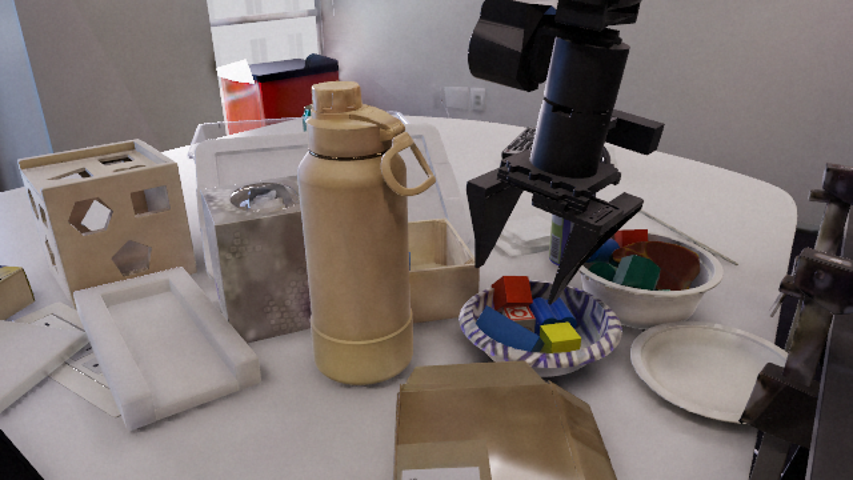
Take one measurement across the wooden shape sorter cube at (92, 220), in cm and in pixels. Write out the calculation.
Real span ≈ 17.0 cm
Opposite edges: (40, 236), (183, 194)
Apparent span = sqrt((183 - 40)^2 + (236 - 194)^2) = 149 px
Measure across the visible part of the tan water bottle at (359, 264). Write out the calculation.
Real span ≈ 8.8 cm
Opposite edges: (307, 269), (409, 260)
Apparent span = sqrt((409 - 307)^2 + (269 - 260)^2) = 102 px
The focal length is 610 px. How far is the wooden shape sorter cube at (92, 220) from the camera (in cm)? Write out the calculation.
Distance from the camera = focal length * real span / apparent span = 610 * 17.0 / 149 = 69.6 cm
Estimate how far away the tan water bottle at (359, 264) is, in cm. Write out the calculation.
Distance from the camera = focal length * real span / apparent span = 610 * 8.8 / 102 = 52.6 cm
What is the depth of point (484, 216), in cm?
53.0
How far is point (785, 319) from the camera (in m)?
2.05
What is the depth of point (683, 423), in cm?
50.5
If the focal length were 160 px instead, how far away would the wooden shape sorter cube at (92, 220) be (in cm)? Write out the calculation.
Distance from the camera = focal length * real span / apparent span = 160 * 17.0 / 149 = 18.3 cm
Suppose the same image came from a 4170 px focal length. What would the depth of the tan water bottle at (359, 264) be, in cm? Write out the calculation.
Distance from the camera = focal length * real span / apparent span = 4170 * 8.8 / 102 = 359.8 cm
